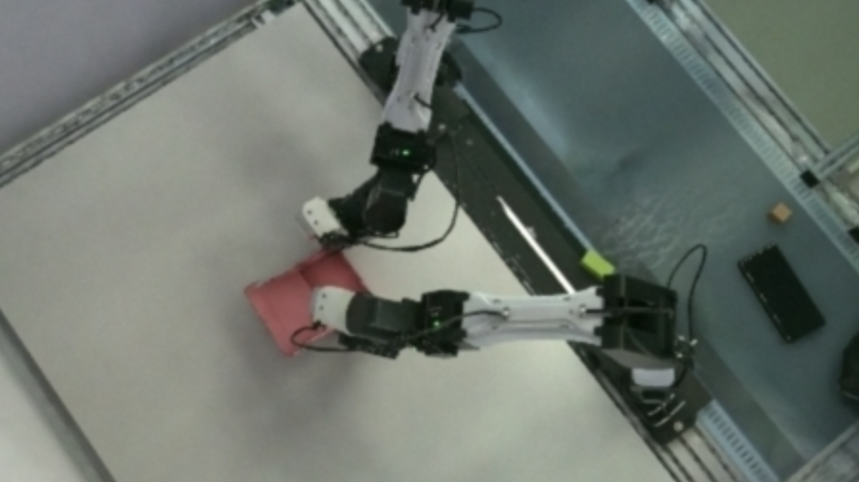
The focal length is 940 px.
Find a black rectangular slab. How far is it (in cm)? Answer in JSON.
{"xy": [798, 321], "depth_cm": 154.0}
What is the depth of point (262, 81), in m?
1.601
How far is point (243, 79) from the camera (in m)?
1.600
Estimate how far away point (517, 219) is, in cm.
156.6
